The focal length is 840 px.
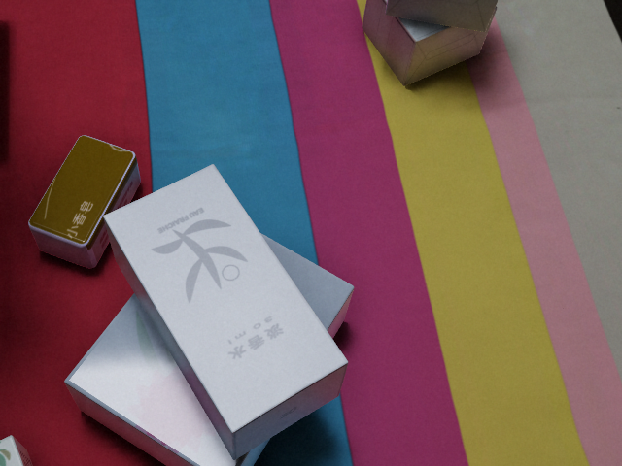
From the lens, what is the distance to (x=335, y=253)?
0.349 m

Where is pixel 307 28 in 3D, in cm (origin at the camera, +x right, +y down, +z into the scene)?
(-0.2, -9.8, 40.5)

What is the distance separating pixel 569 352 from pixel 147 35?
23.6 cm

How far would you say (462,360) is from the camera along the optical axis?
0.331 m

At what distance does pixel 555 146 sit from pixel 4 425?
0.851ft

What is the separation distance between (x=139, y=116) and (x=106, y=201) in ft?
0.199

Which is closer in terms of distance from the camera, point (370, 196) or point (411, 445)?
point (411, 445)

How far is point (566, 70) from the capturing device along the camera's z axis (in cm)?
40.3

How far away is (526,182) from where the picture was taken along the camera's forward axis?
14.69 inches

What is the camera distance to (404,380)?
1.069ft

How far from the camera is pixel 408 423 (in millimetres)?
318

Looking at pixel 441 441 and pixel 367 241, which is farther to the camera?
pixel 367 241

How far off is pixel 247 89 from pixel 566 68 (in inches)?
6.03

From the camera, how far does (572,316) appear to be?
0.344 meters

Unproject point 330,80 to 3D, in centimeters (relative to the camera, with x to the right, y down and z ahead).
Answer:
(0.9, -7.1, 39.1)

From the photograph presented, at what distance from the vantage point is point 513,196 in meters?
0.369

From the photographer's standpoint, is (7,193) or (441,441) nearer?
(441,441)
